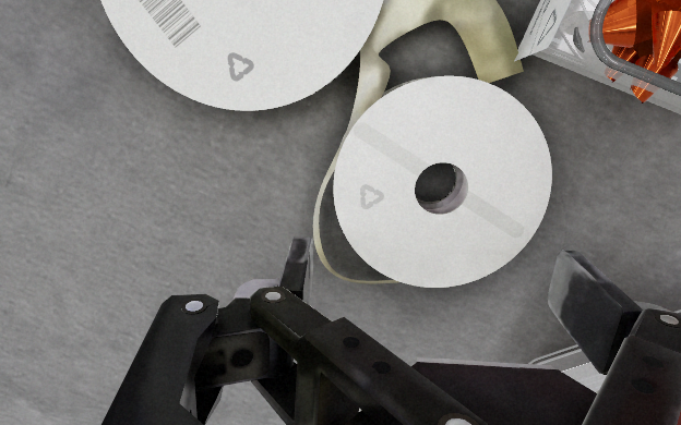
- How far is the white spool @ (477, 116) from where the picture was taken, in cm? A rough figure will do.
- Approximately 16 cm
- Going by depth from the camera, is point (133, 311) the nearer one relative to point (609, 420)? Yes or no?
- No
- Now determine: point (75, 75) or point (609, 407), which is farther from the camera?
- Point (75, 75)
